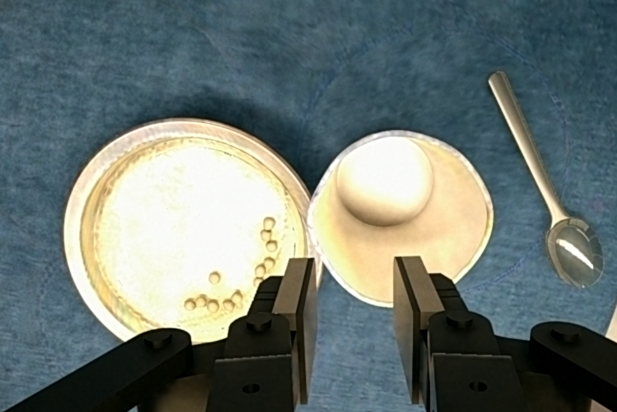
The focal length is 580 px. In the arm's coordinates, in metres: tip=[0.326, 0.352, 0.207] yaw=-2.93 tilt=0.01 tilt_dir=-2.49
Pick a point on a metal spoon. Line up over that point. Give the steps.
Metal spoon: at (571, 253)
Where the gripper would land: (346, 168)
Gap right in the image ≈ 0.128 m
Gap up in the image ≈ -0.054 m
Image right, in the arm's axes = (cos(yaw), sin(yaw)) = (cos(-2.93), sin(-2.93)) = (-0.978, -0.210)
Image up, in the arm's axes = (-sin(yaw), cos(yaw)) = (0.210, -0.978)
Move = gap right × image right + gap up × image up = 0.128 × (-0.978, -0.210) + (-0.054) × (0.210, -0.978) = (-0.137, 0.026) m
Goal = tip + move = (0.326, 0.352) + (-0.137, 0.026) = (0.189, 0.378) m
Length of the move = √((-0.137)² + 0.026²) = 0.139 m
Lined up already (within 0.02 m)? 0.139 ≥ 0.02, so no
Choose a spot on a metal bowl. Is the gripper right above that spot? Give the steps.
Metal bowl: at (97, 191)
Where the gripper would land: (346, 168)
Gap right in the image ≈ -0.130 m
Gap up in the image ≈ -0.004 m
Image right, in the arm's axes = (cos(yaw), sin(yaw)) = (cos(-2.93), sin(-2.93)) = (-0.978, -0.210)
Image up, in the arm's axes = (-sin(yaw), cos(yaw)) = (0.210, -0.978)
Move = gap right × image right + gap up × image up = -0.130 × (-0.978, -0.210) + (-0.004) × (0.210, -0.978) = (0.126, 0.031) m
Goal = tip + move = (0.326, 0.352) + (0.126, 0.031) = (0.452, 0.383) m
Length of the move = √(0.126² + 0.031²) = 0.130 m
Lined up (within 0.02 m)? 0.130 ≥ 0.02, so no
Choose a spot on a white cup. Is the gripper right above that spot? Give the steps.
White cup: at (406, 209)
Where the gripper would land: (346, 168)
Gap right in the image ≈ 0.033 m
Gap up in the image ≈ -0.024 m
Image right, in the arm's axes = (cos(yaw), sin(yaw)) = (cos(-2.93), sin(-2.93)) = (-0.978, -0.210)
Image up, in the arm's axes = (-sin(yaw), cos(yaw)) = (0.210, -0.978)
Move = gap right × image right + gap up × image up = 0.033 × (-0.978, -0.210) + (-0.024) × (0.210, -0.978) = (-0.037, 0.017) m
Goal = tip + move = (0.326, 0.352) + (-0.037, 0.017) = (0.289, 0.369) m
Length of the move = √((-0.037)² + 0.017²) = 0.041 m
Lined up (within 0.02 m)? 0.041 ≥ 0.02, so no
